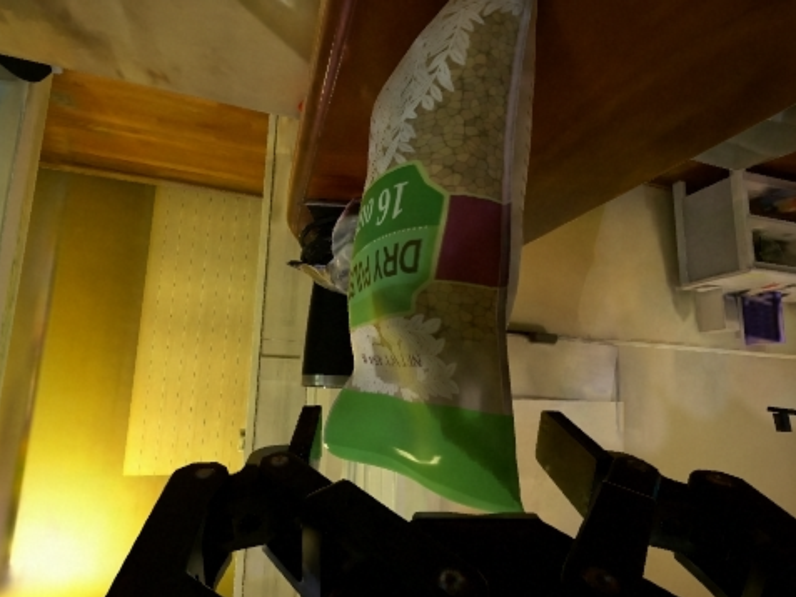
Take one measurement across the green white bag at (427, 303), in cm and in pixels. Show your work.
Real size ~ 19.3 cm
Edges: (422, 486), (435, 18)
Apparent size = sqrt((435 - 422)**2 + (486 - 18)**2) = 468 px
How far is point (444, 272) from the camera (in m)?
0.14
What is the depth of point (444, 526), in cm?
9.3
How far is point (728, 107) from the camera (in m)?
0.24
